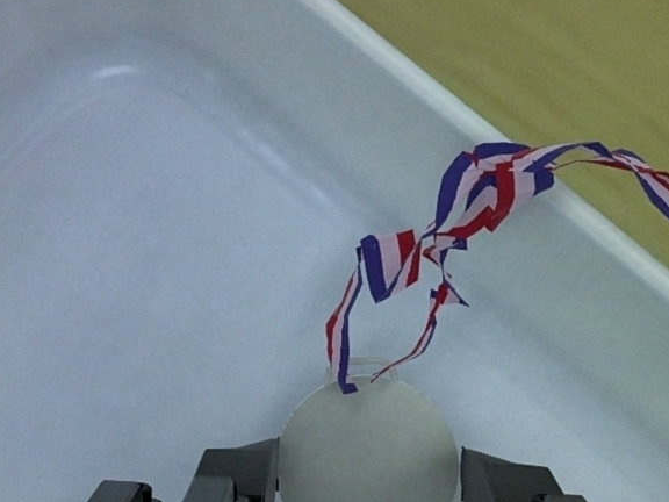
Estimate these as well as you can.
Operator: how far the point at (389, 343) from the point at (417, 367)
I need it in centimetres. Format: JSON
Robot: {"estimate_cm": 0.9}
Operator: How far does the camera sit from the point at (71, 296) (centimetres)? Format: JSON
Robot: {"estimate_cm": 27.2}
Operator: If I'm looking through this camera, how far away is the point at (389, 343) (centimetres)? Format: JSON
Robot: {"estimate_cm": 27.1}
